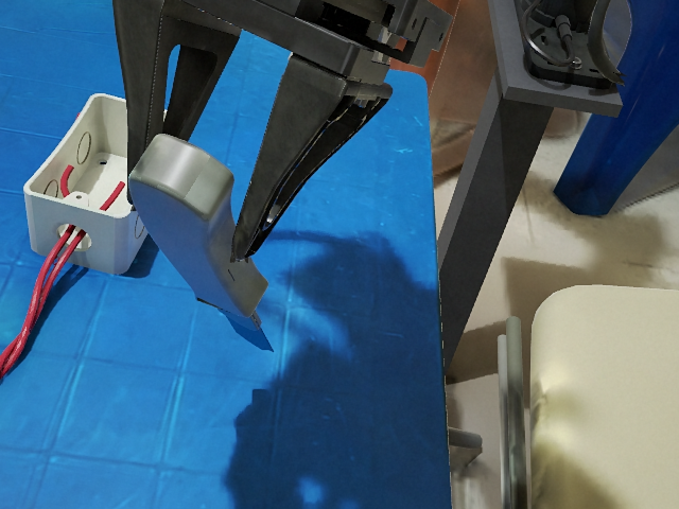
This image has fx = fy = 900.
Kindly provide the distance between the red twisted wires located at (4, 360) and the utility knife located at (170, 207). Report lengths in millimetres. Tell me briefly.
Around 212 mm, point to point.
Is the distance from the camera to the red twisted wires located at (4, 360) greater than the distance to the utility knife located at (170, 207)?
yep
In this picture, how far from the camera is the spot at pixel (135, 66)? Report lengths in millimetres. Tell me briefly.
Roughly 287 mm from the viewpoint.
